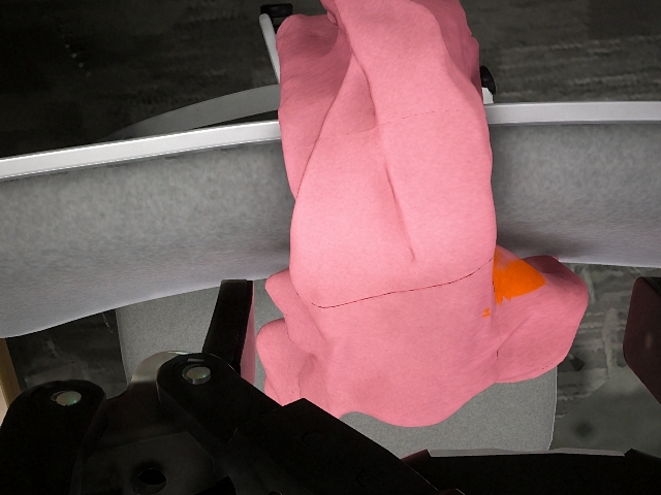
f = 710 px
Of the surface at (178, 457) and the surface at (240, 105), nearest the camera position is the surface at (178, 457).
The distance between the lens and the surface at (401, 302) is 230 mm.
From the lens, the surface at (221, 191) is about 242 mm away.
